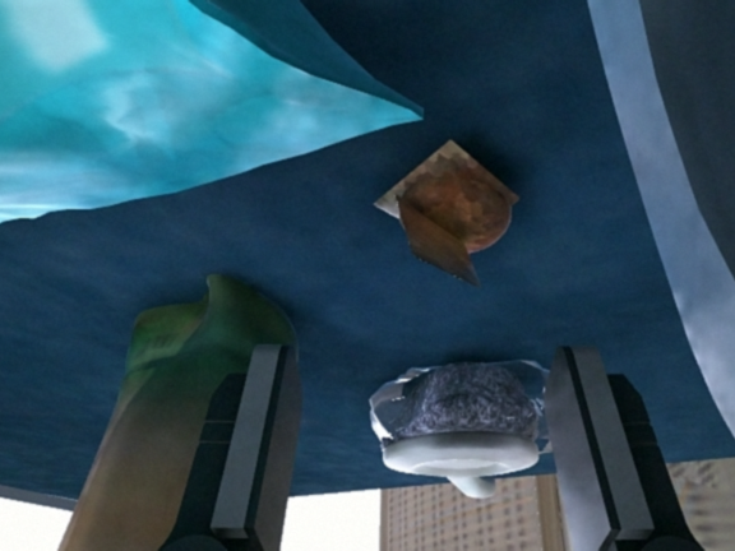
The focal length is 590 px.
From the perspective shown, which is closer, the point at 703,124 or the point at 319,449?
the point at 703,124

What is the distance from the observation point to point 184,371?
195 millimetres

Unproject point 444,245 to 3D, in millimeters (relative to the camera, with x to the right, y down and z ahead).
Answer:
(17, -7, 131)

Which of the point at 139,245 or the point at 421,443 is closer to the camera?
the point at 139,245

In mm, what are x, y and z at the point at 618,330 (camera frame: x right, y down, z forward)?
(100, 22, 228)

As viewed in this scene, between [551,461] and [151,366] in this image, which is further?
[551,461]

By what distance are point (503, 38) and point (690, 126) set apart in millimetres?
63

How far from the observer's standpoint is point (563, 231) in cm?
17.3

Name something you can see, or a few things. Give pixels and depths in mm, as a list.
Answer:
- brown wrapper (438,231): 140 mm

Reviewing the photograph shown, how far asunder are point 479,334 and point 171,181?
162mm

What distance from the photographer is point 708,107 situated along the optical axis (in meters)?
0.067

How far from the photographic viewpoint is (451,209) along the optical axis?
0.143m

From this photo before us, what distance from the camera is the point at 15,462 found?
0.437 meters

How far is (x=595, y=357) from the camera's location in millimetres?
109

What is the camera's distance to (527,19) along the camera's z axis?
11.4cm

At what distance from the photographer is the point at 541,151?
0.474ft

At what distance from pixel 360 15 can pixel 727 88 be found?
70mm

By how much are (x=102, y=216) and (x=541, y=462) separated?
33.8cm
